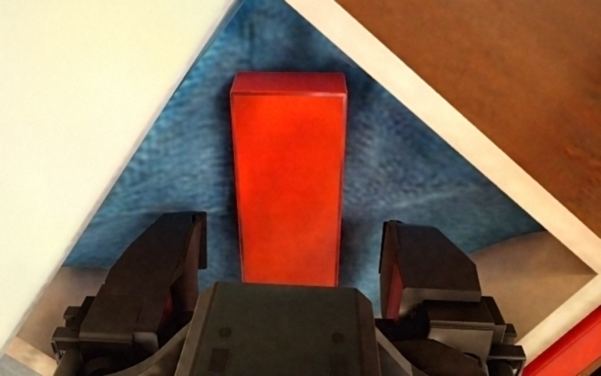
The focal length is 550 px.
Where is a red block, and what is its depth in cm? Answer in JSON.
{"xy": [304, 185], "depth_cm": 14.4}
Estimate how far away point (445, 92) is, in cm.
19.2
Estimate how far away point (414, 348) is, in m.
0.103
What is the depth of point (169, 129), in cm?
14.6
